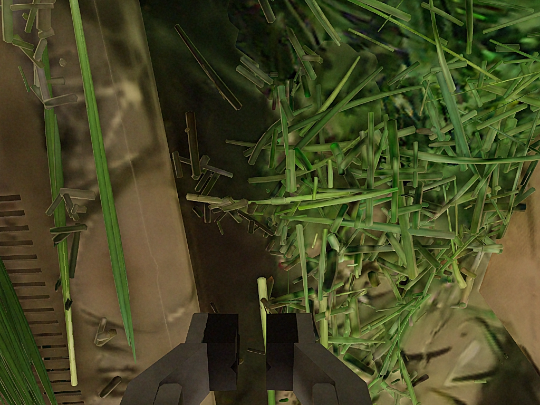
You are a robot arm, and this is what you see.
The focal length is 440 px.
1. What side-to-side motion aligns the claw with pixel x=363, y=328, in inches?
right 3.3
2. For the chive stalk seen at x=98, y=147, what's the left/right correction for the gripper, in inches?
left 4.0
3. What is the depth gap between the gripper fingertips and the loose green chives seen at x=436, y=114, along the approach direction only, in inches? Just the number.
7.1
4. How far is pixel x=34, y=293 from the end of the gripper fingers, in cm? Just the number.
23.3
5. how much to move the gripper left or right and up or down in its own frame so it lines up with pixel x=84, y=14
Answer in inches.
left 4.0, then up 4.0
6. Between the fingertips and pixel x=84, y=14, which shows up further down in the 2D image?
the fingertips
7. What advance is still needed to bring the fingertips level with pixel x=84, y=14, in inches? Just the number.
5.9
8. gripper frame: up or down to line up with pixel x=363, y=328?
down
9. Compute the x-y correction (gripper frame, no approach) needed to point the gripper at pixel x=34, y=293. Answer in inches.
left 6.4, then down 3.2
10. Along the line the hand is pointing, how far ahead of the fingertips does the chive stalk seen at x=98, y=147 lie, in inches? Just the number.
5.7
